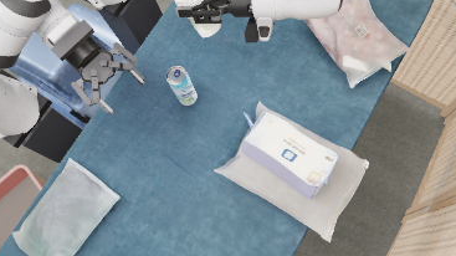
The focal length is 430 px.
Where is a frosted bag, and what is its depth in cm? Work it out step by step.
Pixel: (359, 46)
Edge pixels: (331, 57), (378, 21)
Span in the image = sqrt((378 - 331)**2 + (57 - 21)**2) = 59 px
True span ~ 16.4 cm
Depth = focal length * true span / span in the image = 430 * 16.4 / 59 = 119.5 cm
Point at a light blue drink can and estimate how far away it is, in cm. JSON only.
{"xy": [188, 91], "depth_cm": 116.6}
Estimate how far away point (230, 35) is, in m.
1.292
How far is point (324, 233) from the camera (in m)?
1.085
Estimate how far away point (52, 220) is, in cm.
117.3
